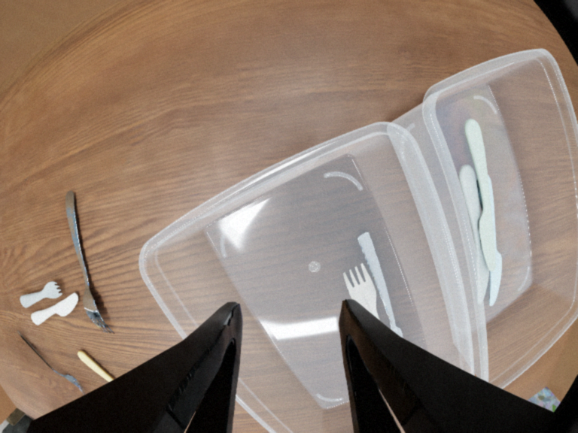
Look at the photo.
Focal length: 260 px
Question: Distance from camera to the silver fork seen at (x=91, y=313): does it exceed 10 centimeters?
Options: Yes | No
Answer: Yes

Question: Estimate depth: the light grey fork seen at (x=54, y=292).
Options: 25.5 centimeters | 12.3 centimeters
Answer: 25.5 centimeters

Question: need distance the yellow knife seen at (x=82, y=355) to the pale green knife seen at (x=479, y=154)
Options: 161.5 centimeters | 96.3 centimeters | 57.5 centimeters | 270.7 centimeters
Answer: 57.5 centimeters

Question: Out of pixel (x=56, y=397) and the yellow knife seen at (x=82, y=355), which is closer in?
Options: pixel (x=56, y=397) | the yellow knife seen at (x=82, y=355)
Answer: the yellow knife seen at (x=82, y=355)

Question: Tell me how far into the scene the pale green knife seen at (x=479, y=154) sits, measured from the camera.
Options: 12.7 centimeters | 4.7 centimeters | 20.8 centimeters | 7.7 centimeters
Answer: 20.8 centimeters

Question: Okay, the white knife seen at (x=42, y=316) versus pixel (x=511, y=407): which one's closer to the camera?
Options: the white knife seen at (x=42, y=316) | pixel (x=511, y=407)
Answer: pixel (x=511, y=407)

